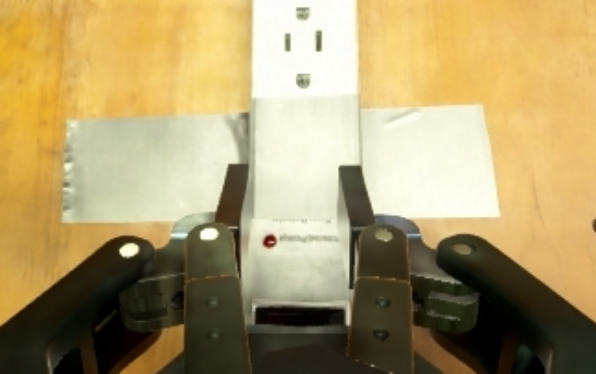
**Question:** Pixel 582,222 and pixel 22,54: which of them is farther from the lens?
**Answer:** Pixel 22,54.

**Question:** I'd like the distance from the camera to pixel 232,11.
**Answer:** 268 millimeters.

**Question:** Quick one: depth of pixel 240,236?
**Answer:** 161 millimeters.

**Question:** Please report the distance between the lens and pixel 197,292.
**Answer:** 126 millimeters.

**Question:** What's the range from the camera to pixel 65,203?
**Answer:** 269 millimeters.

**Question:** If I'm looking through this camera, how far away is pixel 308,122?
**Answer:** 231 millimeters.

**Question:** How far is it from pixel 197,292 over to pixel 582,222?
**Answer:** 177 millimeters.

